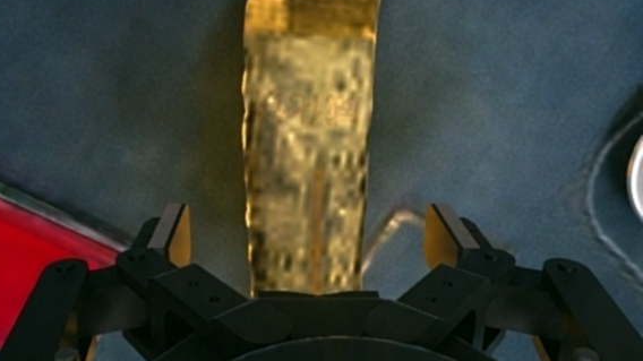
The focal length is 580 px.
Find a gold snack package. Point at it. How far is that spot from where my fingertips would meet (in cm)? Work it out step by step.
Where the fingertips would meet: at (306, 221), depth ≈ 21.5 cm
Gold snack package: at (294, 143), depth ≈ 21.6 cm
Ahead = object depth − fingertip depth = 21.6 − 21.5 = 0.1 cm
Right of the fingertips ≈ -0.4 cm
Down from the fingertips ≈ -2.9 cm
Straight-line distance = √(ahead² + right² + down²) = √(0.1² + (-0.4)² + (-2.9)²) = 2.9 cm
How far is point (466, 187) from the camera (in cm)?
26.8
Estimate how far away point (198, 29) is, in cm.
24.5
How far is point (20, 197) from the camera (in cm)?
26.2
